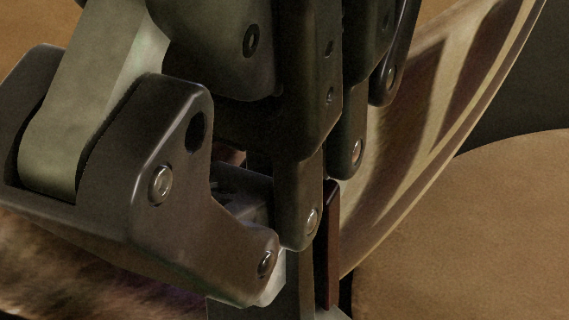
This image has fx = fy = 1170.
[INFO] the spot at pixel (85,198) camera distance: 14.5 cm
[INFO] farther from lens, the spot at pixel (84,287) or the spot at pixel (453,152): the spot at pixel (453,152)
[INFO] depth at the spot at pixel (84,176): 14.6 cm
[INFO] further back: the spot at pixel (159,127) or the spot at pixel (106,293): the spot at pixel (106,293)
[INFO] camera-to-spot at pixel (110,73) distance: 15.1 cm
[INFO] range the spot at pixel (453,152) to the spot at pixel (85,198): 21.3 cm
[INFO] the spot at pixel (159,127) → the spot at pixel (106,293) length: 15.7 cm
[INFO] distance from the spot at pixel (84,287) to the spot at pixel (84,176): 15.1 cm
